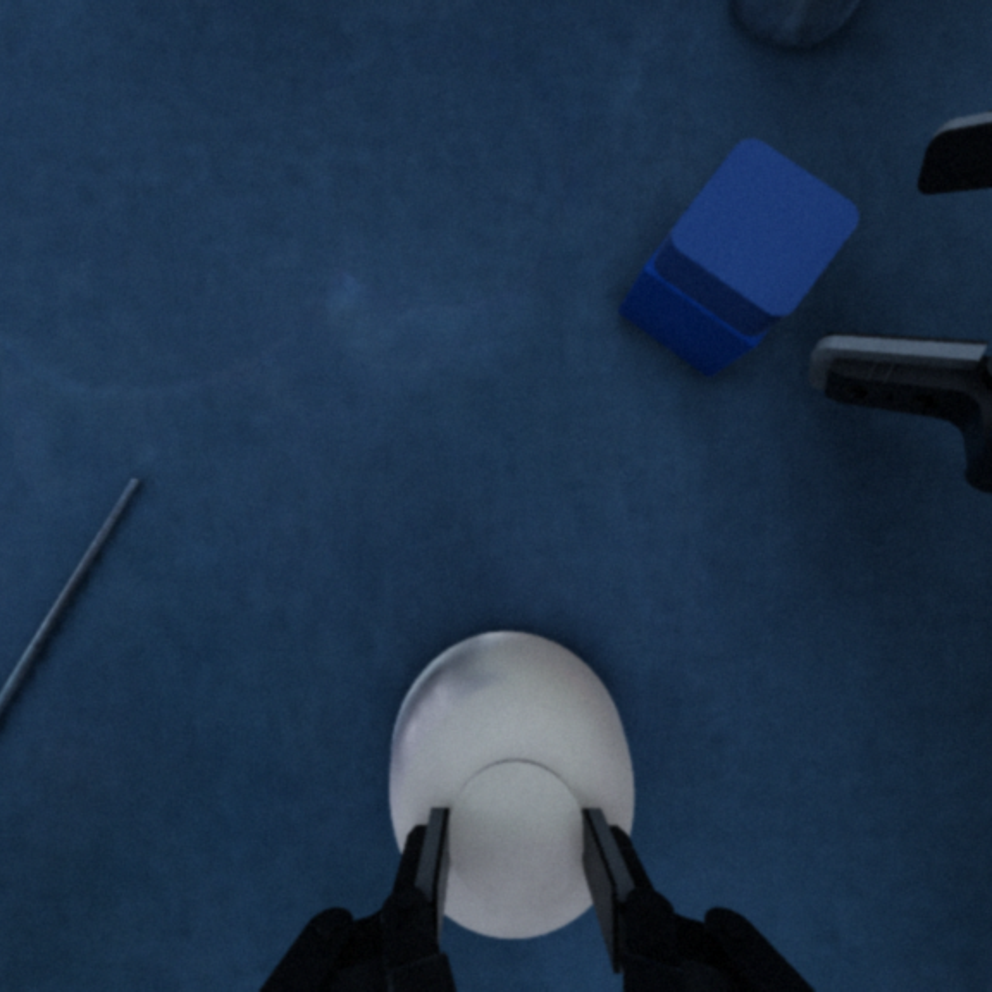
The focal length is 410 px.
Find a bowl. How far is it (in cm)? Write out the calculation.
Position in the image: (489, 750)
Edge pixels: (389, 785), (633, 785)
Size in pixels = 633 − 389 = 244 px
True size ≈ 9.7 cm
Distance from the camera = focal length × true size ÷ size in pixels = 410 × 9.7 ÷ 244 = 16.3 cm
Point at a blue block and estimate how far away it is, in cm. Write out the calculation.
Position in the image: (753, 209)
Edge pixels: (680, 217), (798, 304)
Size in pixels = √((798 − 680)² + (304 − 217)²) = 147 px
True size ≈ 6.0 cm
Distance from the camera = focal length × true size ÷ size in pixels = 410 × 6.0 ÷ 147 = 16.7 cm
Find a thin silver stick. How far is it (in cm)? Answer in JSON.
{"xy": [105, 529], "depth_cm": 22.0}
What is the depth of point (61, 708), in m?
0.218
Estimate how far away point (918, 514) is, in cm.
21.9
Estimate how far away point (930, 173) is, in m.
0.152
